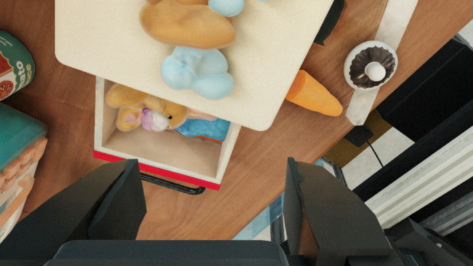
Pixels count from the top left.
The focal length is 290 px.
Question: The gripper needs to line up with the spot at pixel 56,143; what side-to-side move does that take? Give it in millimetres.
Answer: 212 to the left

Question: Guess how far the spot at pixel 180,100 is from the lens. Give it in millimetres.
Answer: 199

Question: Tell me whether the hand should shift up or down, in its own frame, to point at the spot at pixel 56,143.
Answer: down

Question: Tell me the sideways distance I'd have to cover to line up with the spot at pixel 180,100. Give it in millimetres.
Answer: 30 to the left

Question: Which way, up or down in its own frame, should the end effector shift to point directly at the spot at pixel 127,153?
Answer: down

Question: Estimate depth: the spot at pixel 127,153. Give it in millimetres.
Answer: 250

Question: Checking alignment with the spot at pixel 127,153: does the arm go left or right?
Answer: left

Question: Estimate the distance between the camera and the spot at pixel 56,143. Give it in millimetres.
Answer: 359

